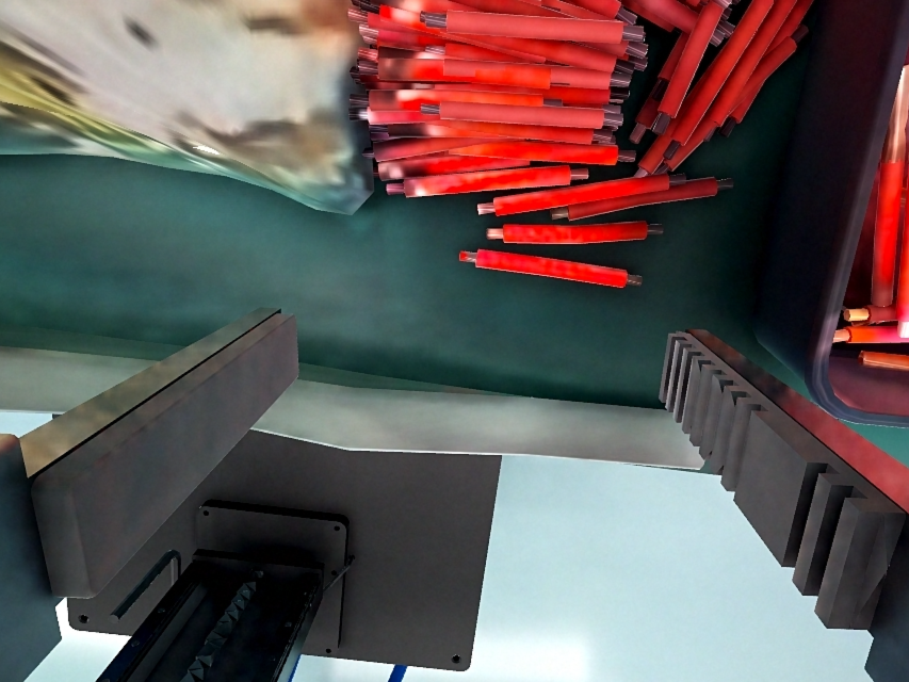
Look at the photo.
delta to the stray wire at (x=539, y=266) (gripper frame)	right by 1.5 cm; up by 0.4 cm; forward by 6.7 cm
hand lateral shift for the spot at pixel (x=386, y=99)	left by 2.4 cm
side offset from the fingertips to the spot at pixel (x=12, y=44)	left by 8.5 cm
gripper advance to level with the spot at pixel (x=12, y=44)	2.0 cm
tool tip to the spot at pixel (x=386, y=99) along axis	5.4 cm
